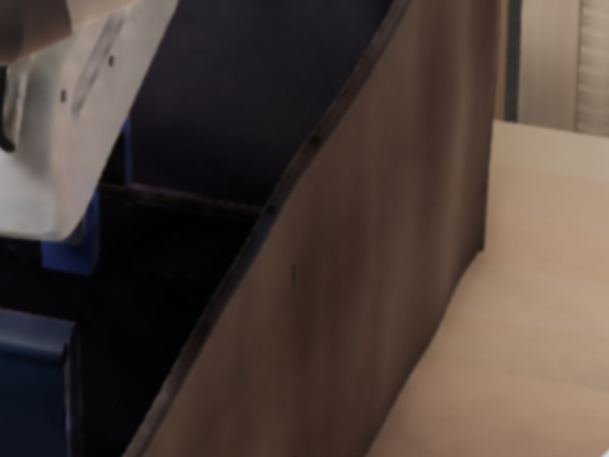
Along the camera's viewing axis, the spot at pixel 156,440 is 2.2 m out.
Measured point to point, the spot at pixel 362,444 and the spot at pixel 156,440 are 0.3 m apart.
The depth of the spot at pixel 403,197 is 2.4 m.
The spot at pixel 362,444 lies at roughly 2.4 m from the camera.
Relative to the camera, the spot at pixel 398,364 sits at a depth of 2.4 m.
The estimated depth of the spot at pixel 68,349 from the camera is 2.3 m.
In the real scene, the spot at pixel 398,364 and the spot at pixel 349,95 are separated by 0.2 m, point to point.
